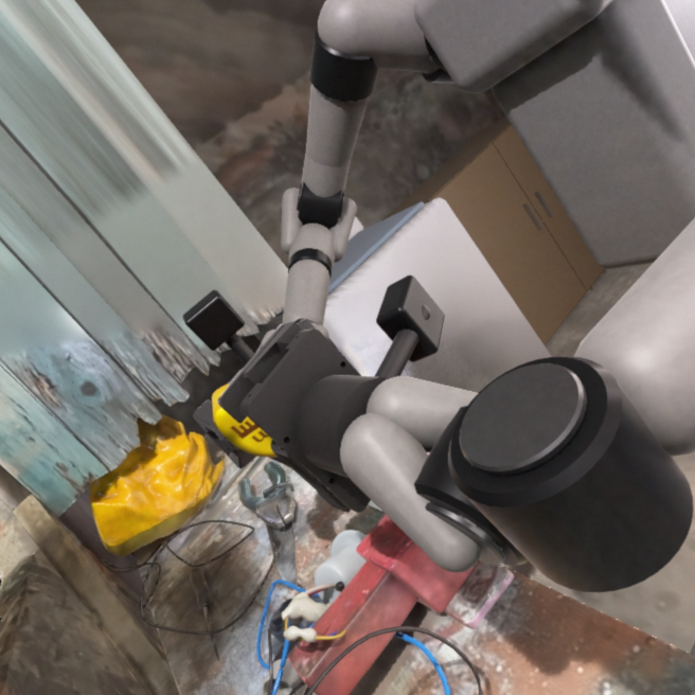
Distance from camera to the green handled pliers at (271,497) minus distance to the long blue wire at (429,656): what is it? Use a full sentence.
With the long blue wire at (429,656) set to zero depth, the green handled pliers at (271,497) sits at 35.5 centimetres.
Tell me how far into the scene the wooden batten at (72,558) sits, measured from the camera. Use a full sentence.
The camera sees the wooden batten at (72,558) at a depth of 72.2 centimetres.
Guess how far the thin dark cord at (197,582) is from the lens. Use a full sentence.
The distance from the camera to the thin dark cord at (197,582) is 69.3 centimetres.
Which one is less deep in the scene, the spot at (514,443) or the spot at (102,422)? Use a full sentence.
Comparing the spot at (514,443) with the spot at (102,422), the nearer to the camera is the spot at (514,443).
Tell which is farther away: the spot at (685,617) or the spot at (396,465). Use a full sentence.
Between the spot at (396,465) and the spot at (685,617), the one that lies farther from the camera is the spot at (685,617).
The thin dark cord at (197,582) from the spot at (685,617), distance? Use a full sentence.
The actual distance between the thin dark cord at (197,582) and the spot at (685,617) is close to 113.4 centimetres.
